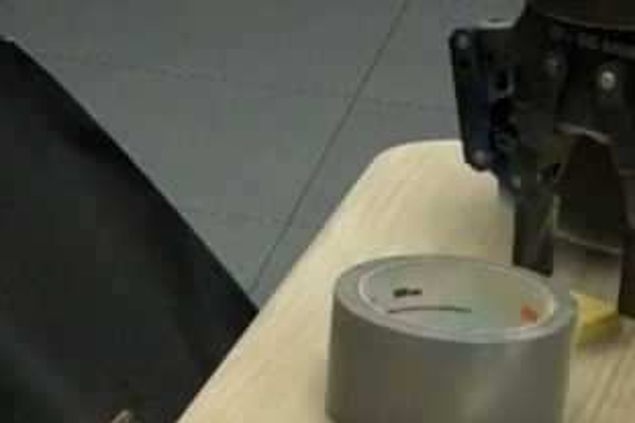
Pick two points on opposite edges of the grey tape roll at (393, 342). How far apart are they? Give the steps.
Real size ≈ 9.1 cm
Edges: (329, 347), (571, 369)
Apparent size = √((571 - 329)² + (369 - 347)²) = 243 px
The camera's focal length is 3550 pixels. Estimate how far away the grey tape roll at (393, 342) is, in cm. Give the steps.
Distance from the camera = focal length · real size / apparent size = 3550 · 9.1 / 243 = 132.9 cm
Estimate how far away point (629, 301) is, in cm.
142.5
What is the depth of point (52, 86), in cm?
191.4
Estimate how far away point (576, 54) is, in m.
1.41
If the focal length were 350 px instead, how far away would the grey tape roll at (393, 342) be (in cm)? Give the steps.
Distance from the camera = focal length · real size / apparent size = 350 · 9.1 / 243 = 13.1 cm
